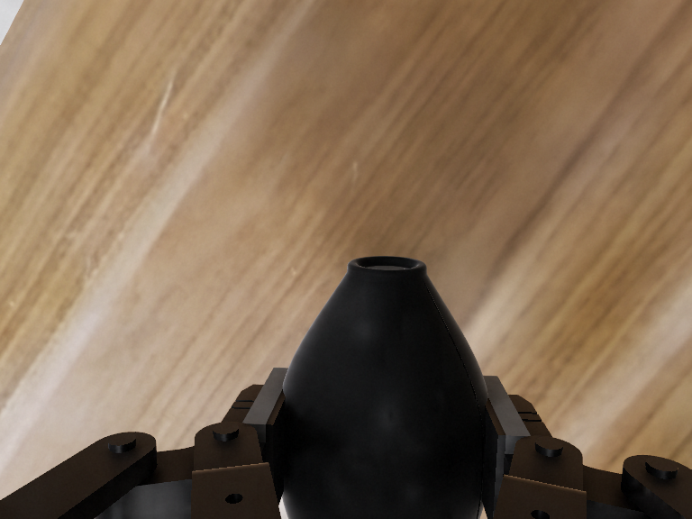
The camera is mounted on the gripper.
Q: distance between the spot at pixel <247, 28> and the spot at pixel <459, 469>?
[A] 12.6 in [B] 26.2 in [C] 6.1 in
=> [C]
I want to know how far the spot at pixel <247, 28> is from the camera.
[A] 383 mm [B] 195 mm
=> [B]
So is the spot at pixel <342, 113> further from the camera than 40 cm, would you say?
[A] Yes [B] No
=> [B]
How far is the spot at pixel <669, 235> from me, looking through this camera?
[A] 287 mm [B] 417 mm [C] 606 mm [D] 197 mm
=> [D]
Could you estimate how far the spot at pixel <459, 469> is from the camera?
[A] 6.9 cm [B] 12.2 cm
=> [B]
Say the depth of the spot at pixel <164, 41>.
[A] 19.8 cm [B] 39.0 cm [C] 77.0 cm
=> [A]
